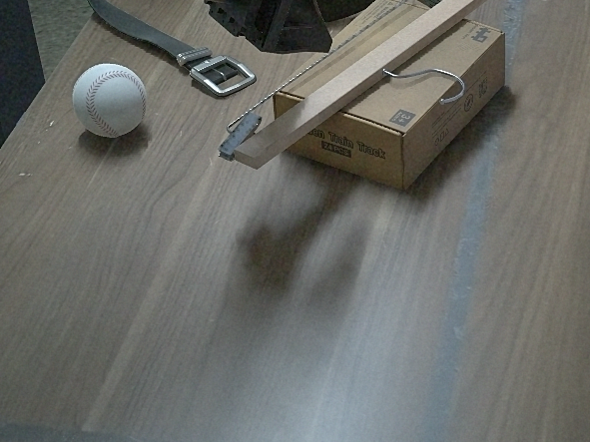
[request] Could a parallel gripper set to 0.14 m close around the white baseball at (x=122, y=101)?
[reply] Yes
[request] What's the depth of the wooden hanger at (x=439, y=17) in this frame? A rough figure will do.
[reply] Approx. 1.4 m
